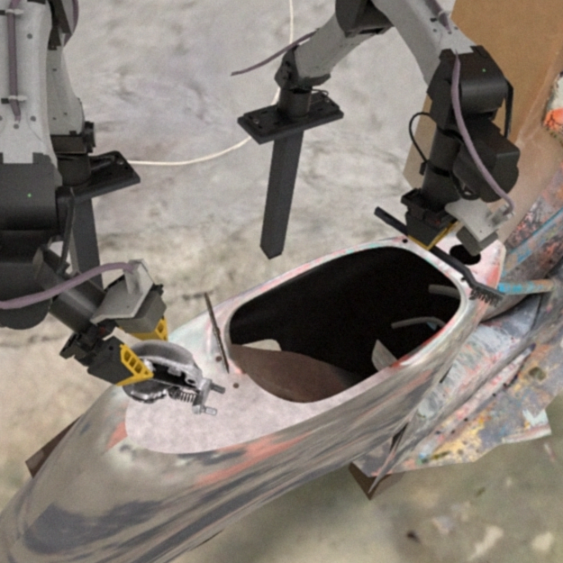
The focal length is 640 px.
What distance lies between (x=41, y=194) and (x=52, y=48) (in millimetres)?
237

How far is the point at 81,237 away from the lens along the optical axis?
3.831 feet

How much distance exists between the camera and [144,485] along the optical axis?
0.777 metres

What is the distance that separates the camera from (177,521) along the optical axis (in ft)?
2.620

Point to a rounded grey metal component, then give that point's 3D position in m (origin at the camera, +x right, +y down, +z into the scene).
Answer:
(177,361), at (-0.119, 0.092, 0.737)

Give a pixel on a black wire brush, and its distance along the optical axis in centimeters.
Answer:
[466, 274], 93.5 centimeters

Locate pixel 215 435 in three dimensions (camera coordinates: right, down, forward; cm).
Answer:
(-8.2, 19.3, 80.1)

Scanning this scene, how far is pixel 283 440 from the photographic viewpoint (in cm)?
80.6

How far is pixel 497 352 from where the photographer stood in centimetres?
143.4

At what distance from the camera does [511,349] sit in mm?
1469

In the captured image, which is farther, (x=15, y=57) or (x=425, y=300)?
(x=425, y=300)

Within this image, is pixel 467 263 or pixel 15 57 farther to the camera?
pixel 467 263

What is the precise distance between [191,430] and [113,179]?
497 mm

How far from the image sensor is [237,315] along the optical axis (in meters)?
1.017

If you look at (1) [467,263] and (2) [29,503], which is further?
(1) [467,263]

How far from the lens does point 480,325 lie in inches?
58.43

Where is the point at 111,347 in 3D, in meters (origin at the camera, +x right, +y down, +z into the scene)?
(-0.188, 0.073, 0.711)

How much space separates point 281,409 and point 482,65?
0.496 m

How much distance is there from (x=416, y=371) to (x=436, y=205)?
9.13 inches
